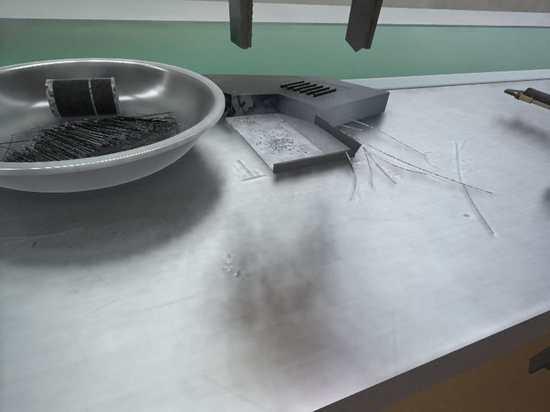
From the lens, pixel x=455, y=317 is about 155 millimetres away.
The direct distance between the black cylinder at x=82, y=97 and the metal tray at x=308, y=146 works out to 184 millimetres.
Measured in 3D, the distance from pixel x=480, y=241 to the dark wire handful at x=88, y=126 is 285 millimetres.
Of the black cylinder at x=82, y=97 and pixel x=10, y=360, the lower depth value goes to pixel x=10, y=360.
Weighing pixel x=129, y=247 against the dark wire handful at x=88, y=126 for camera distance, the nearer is pixel x=129, y=247.
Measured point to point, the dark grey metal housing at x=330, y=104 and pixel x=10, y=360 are 276 millimetres apart.
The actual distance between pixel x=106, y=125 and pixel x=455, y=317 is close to 268 millimetres.
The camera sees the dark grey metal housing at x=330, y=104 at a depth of 304 millimetres.
